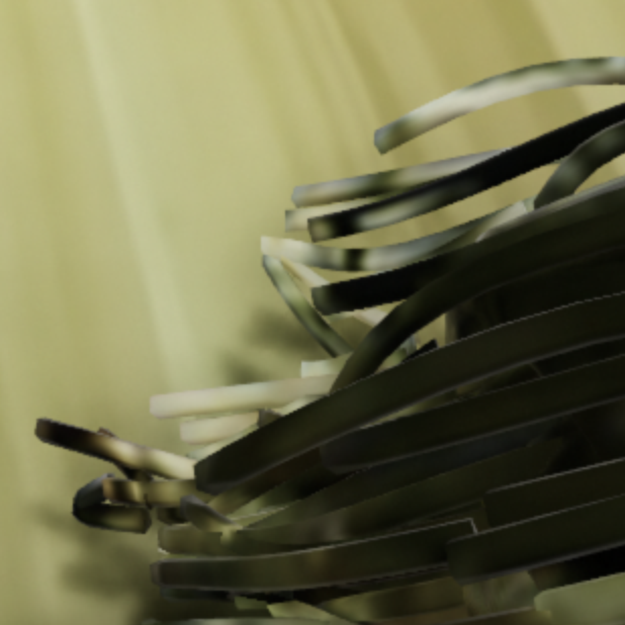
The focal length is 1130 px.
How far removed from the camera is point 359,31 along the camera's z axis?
0.222 m

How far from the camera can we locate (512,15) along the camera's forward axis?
22.7cm

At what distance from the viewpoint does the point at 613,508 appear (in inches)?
3.25

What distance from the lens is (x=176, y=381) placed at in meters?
0.187

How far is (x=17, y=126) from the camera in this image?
0.205m

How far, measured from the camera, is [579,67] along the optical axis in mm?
134

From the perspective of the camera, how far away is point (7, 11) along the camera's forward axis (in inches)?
8.52

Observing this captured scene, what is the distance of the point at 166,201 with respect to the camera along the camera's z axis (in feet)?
0.661
